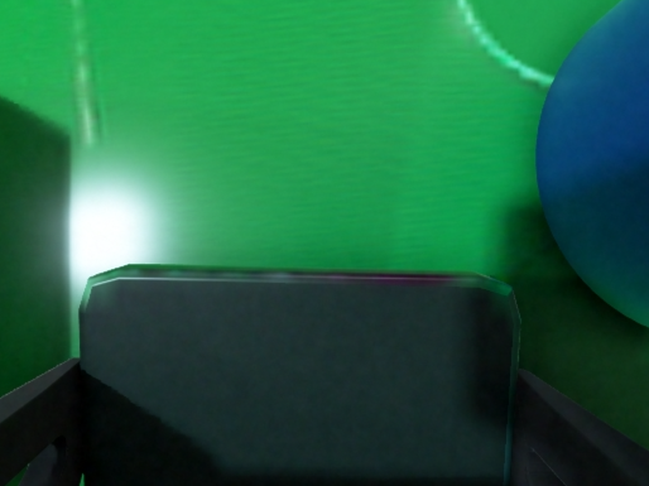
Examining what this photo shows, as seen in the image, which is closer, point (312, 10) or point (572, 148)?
point (572, 148)

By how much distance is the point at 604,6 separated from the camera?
0.454 ft

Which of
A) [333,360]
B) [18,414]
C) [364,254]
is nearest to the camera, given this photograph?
[18,414]

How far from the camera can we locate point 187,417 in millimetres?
105

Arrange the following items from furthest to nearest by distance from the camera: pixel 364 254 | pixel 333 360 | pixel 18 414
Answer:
pixel 364 254 → pixel 333 360 → pixel 18 414

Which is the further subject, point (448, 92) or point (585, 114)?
point (448, 92)

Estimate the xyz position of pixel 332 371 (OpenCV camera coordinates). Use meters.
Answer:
(0.001, 0.023, 0.105)

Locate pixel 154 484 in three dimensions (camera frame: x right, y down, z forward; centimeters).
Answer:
(-3.1, 4.5, 10.7)

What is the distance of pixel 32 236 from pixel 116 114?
0.114ft

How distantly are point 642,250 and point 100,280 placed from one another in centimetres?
9.3

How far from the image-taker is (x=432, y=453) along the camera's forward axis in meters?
0.107

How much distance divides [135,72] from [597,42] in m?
0.098

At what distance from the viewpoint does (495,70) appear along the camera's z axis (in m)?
0.137

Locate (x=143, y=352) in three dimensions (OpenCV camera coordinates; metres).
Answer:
(-0.033, 0.020, 0.104)

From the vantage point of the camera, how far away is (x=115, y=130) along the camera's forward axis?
0.135 m

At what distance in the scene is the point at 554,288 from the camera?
0.446 ft

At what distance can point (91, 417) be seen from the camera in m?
0.105

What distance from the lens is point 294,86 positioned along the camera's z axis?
0.448 ft

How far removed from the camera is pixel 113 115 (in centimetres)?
13.5

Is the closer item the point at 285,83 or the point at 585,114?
the point at 585,114

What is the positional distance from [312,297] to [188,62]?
0.068 m

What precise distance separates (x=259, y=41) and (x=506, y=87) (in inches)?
2.27

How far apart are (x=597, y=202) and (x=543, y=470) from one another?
0.158 feet
